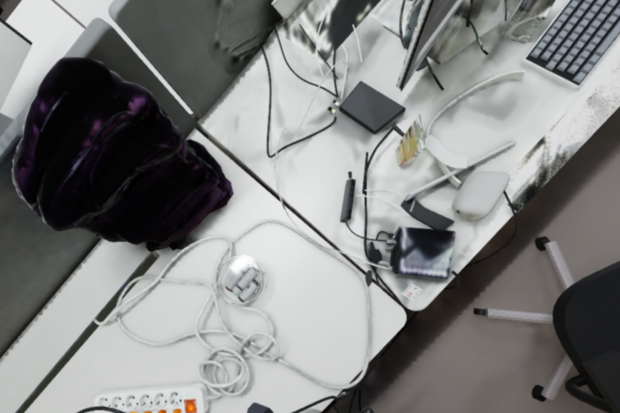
**Question:** How far from the camera would you say the light grey rounded box @ column 478, row 200 is in m?
**Answer:** 0.743

**Question:** Could you estimate how far the keyboard is from the camera in m?
**Answer:** 0.785

**Question:** Measure longest side of the black power brick @ column 380, row 115. In m, please.
**Answer:** 0.131

**Question:** Measure the straight-line distance from the black power brick @ column 380, row 115 to the light grey rounded box @ column 478, row 200. In m, please.
**Answer:** 0.305

